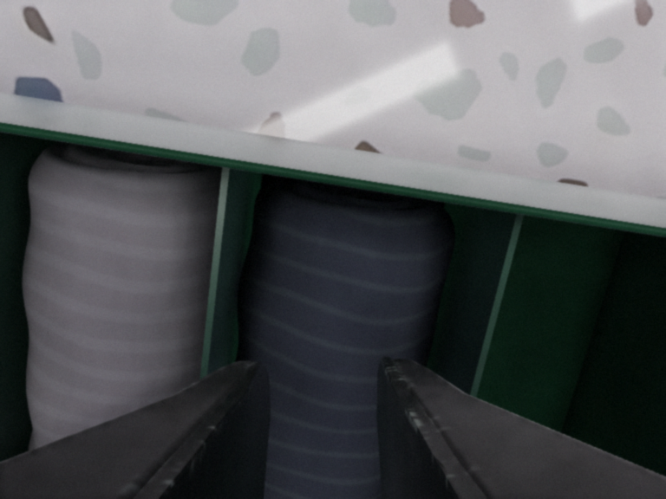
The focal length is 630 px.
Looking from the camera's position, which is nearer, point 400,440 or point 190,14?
point 400,440

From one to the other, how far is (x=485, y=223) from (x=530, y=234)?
0.06m

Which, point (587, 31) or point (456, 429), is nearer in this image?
point (456, 429)

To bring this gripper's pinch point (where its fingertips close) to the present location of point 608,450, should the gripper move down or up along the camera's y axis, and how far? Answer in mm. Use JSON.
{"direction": "down", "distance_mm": 27}

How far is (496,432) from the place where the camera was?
6.1cm

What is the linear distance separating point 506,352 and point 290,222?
106mm

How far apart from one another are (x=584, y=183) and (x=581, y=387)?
7.0cm

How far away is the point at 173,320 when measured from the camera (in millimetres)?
155

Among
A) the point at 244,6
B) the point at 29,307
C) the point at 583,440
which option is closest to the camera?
the point at 29,307

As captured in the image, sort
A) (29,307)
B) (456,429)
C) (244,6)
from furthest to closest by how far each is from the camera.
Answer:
(244,6), (29,307), (456,429)

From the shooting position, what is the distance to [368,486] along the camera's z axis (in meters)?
0.17

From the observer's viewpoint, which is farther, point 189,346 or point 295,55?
point 295,55

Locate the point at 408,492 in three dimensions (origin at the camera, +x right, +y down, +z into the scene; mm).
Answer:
(8, 27, 69)

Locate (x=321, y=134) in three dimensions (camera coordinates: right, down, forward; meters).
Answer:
(-0.004, -0.036, 0.197)

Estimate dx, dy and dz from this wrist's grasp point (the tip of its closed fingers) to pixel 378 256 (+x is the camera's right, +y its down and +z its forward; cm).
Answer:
(1.2, -3.3, 4.4)

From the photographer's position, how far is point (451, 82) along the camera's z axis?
192 millimetres

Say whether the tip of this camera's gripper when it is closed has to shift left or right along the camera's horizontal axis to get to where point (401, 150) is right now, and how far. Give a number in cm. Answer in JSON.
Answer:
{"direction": "right", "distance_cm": 2.3}

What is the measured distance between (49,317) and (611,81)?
0.563 feet

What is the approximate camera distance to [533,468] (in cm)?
5.2

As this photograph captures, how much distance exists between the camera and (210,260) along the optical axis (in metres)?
0.16

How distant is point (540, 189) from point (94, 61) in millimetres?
135

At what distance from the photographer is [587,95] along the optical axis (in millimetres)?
193

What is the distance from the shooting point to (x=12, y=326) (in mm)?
174

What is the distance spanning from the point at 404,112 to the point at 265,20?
0.05 m

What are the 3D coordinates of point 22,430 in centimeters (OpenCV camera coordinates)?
(-9.5, 5.5, 19.2)

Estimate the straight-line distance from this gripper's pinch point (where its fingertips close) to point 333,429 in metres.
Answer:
0.06

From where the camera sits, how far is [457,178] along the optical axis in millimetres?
146
